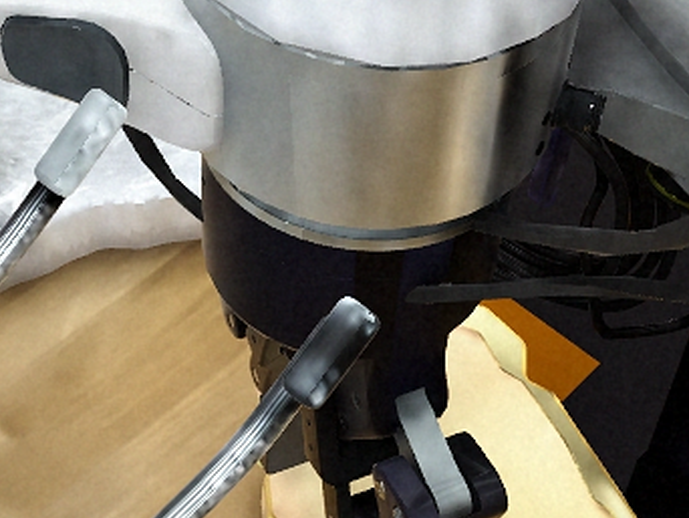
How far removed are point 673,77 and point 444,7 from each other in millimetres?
95

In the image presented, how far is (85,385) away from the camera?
0.608 metres

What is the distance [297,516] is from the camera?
1.738 feet

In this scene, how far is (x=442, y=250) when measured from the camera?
364mm

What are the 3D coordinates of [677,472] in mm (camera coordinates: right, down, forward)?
(203, 130, 971)

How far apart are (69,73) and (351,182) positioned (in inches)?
2.70

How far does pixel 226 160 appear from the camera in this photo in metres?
0.344

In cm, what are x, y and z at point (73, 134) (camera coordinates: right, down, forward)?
(-3.0, -1.4, 18.3)

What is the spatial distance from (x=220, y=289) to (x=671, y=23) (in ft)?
0.413

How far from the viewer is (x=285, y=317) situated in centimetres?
38.0

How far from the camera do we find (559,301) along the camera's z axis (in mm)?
856

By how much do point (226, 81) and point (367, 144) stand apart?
31 mm

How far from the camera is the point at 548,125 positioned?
1.156ft

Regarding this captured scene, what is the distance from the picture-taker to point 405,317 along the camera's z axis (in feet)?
1.237

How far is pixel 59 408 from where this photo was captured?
60.2 centimetres

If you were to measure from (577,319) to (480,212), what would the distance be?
1232 mm

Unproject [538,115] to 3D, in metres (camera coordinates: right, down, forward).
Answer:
(0.041, -0.030, 0.340)

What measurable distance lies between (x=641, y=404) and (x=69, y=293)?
3.156ft
